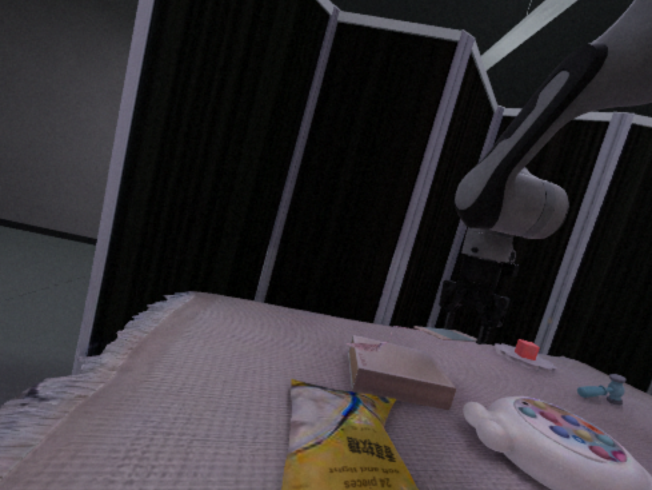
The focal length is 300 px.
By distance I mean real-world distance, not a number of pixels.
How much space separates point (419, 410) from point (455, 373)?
238mm

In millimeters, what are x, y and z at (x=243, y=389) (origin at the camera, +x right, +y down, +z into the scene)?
(-102, 201, 407)

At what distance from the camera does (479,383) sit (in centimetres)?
57.3

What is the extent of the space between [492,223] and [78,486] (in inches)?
20.65

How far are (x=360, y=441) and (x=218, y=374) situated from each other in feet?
0.746

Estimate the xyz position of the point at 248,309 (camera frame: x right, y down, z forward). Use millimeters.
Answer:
(-169, 170, 757)

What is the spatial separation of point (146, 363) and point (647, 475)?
687 mm

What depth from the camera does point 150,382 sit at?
390mm

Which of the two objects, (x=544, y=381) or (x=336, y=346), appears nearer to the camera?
(x=336, y=346)

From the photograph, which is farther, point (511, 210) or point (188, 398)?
point (511, 210)

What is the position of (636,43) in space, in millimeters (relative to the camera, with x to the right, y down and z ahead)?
(333, -209, 285)

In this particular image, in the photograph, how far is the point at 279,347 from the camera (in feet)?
1.848

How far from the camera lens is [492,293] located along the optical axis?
1.699 ft

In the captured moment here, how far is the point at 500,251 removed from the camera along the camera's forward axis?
505 mm

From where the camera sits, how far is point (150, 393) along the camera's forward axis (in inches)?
14.51

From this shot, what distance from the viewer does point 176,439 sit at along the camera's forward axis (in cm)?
30.1

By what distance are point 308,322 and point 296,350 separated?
0.186 meters

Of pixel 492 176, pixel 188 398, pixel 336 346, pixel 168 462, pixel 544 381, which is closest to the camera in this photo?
pixel 168 462

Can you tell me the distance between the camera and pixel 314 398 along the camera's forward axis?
0.376 meters

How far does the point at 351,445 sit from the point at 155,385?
249 millimetres

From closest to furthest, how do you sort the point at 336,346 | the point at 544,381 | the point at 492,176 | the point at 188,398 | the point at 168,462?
the point at 168,462 < the point at 188,398 < the point at 492,176 < the point at 336,346 < the point at 544,381

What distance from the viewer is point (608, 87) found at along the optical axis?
304mm

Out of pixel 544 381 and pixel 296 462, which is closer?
pixel 296 462
